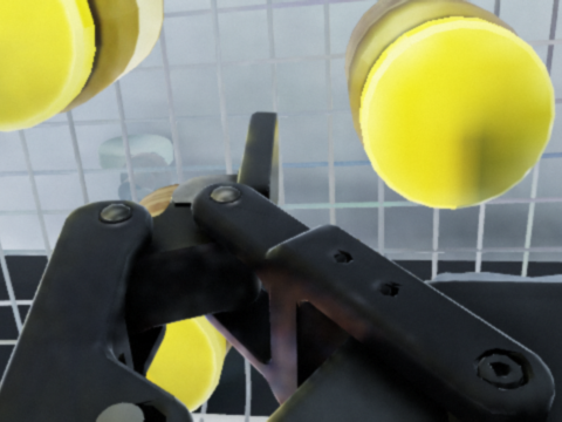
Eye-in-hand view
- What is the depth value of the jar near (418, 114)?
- Around 211 mm
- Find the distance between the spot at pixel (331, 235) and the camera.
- Around 96 mm
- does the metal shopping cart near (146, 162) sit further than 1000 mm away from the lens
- No
